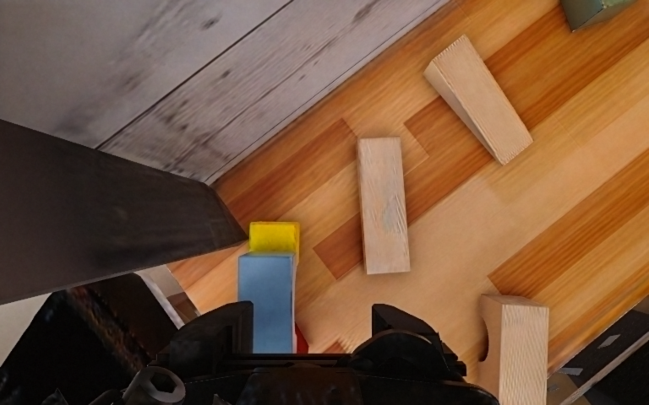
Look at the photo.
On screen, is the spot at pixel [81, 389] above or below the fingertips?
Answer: below
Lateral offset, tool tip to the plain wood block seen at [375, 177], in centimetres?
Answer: right 3.9 centimetres
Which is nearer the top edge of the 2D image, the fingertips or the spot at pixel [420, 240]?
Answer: the spot at pixel [420, 240]
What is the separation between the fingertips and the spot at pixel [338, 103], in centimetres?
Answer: 15.8 centimetres
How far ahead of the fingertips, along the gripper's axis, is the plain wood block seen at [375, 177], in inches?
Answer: 2.7 inches
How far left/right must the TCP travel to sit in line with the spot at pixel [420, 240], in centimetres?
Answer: right 7.3 centimetres
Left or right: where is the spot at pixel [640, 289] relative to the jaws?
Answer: right
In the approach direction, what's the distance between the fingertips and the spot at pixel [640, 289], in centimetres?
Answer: 8.5 centimetres
